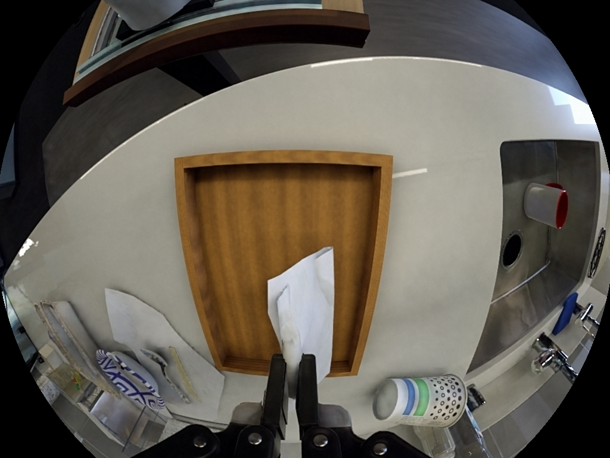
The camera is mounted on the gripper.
(1) how far is it the napkin at (x=289, y=299) to the spot at (x=173, y=180)
Use a full sentence.
Solution: A string stretched from the napkin at (x=289, y=299) to the spot at (x=173, y=180) would measure 14.0 centimeters.
(2) Work out how far the napkin at (x=289, y=299) is from the camera's viewpoint. Use a full sentence.
Solution: The z-distance from the camera to the napkin at (x=289, y=299) is 9.6 centimeters.
(3) Length of the straight line joining the spot at (x=118, y=157) and the wooden tray wall at (x=366, y=312)? Reply in plain English.
Solution: Straight-line distance, the spot at (x=118, y=157) to the wooden tray wall at (x=366, y=312): 27.3 centimeters.
(4) what depth is the blue patterned paper plate at (x=136, y=376) at
Use a full sentence.
Solution: The distance from the camera to the blue patterned paper plate at (x=136, y=376) is 19.2 centimeters.
(5) Is the clamshell box at (x=92, y=344) at a shallower depth than the paper cup at (x=398, y=395)? (yes/no)
Solution: no
(6) How far back from the lens is the wooden tray wall at (x=366, y=312)? Use a full sentence.
Solution: The wooden tray wall at (x=366, y=312) appears at a camera distance of 15.9 centimeters.
(7) How far does the spot at (x=118, y=157) lie from the point of view of this shot? Use a full sentence.
Solution: The spot at (x=118, y=157) sits 14.5 centimeters from the camera.
